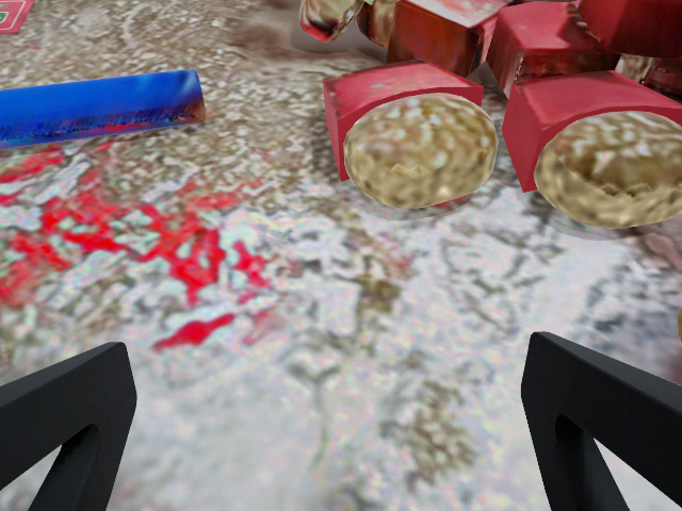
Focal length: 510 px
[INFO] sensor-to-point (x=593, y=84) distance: 25.7 centimetres
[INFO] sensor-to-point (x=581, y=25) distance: 29.3 centimetres
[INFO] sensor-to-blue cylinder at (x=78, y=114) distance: 24.8 centimetres
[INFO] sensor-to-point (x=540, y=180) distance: 23.7 centimetres
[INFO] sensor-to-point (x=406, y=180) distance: 21.7 centimetres
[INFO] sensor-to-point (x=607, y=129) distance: 22.8 centimetres
